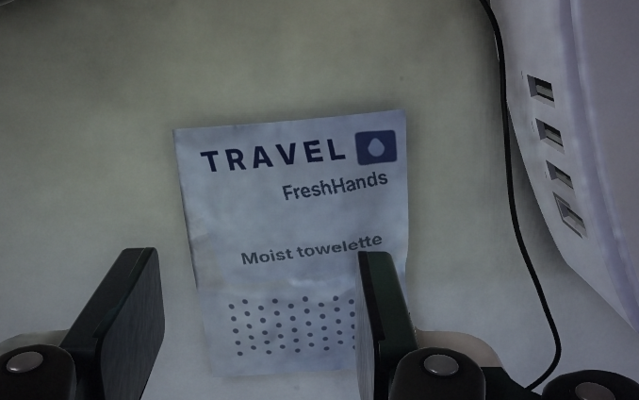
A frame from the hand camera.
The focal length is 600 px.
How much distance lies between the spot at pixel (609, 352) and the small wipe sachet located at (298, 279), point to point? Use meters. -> 0.097
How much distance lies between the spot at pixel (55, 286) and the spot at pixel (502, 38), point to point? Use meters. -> 0.135
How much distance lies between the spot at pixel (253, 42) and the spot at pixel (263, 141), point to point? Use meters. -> 0.025
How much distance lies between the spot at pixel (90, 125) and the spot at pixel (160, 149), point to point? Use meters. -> 0.019
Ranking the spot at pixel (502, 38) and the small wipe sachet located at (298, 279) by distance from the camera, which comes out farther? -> small wipe sachet located at (298, 279)
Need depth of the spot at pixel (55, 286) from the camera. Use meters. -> 0.167
